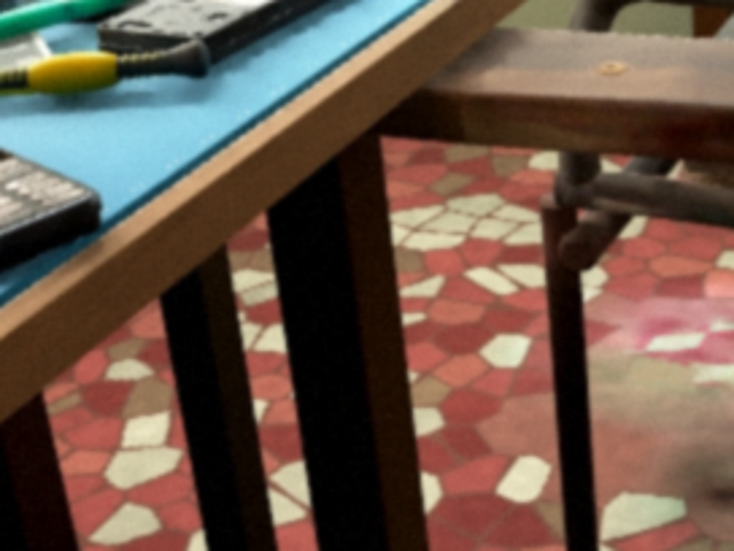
Guess how far the screwdriver at x=36, y=82 is from the lens. Write numbers in words.
fifty-two centimetres
Guess how far the point at x=635, y=465 is from the lens. Write numbers in words.
one hundred sixty-two centimetres
Guess how far the point at x=408, y=447 is from the lens. Write numbers in words.
seventy-two centimetres
Guess how far the point at x=427, y=303 is from the lens. Write numbers in words.
one hundred ninety-nine centimetres
Guess how far the point at x=702, y=368 is from the lens. Write numbers in words.
one hundred seventy-seven centimetres
